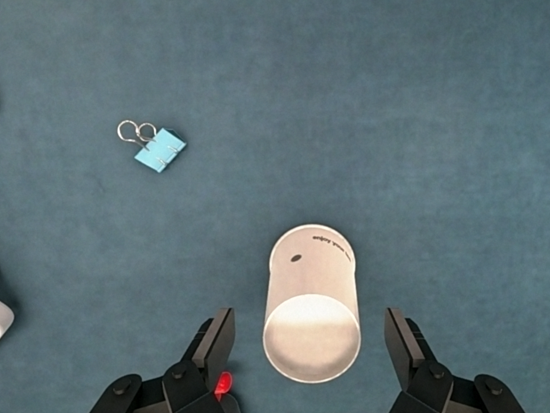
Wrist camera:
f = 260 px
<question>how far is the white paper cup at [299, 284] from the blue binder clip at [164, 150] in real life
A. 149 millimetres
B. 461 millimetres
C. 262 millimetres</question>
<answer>A</answer>
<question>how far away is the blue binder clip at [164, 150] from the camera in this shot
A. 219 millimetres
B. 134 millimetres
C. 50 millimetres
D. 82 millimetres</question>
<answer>A</answer>
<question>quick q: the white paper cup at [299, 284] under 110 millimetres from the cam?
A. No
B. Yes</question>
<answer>A</answer>
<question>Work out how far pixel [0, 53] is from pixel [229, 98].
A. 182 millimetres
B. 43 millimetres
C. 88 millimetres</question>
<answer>A</answer>
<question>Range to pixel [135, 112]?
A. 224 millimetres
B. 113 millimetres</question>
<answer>A</answer>
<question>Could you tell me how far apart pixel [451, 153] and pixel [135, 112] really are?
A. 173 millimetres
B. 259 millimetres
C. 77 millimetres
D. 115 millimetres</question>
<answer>B</answer>
